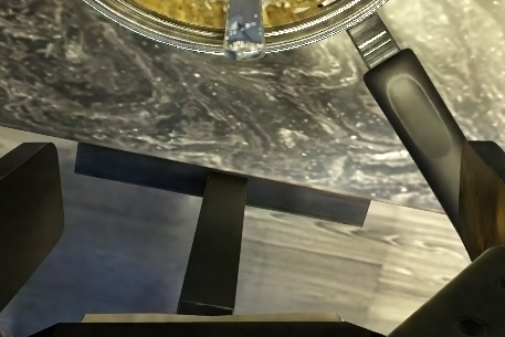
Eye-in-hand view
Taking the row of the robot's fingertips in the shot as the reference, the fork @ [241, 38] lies above it.
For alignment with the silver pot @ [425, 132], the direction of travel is right.
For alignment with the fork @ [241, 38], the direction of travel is left.
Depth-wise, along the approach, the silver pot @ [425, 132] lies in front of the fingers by 4 inches.
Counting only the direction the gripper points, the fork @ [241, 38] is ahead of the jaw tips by 4 inches.
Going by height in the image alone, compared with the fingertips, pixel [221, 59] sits higher.
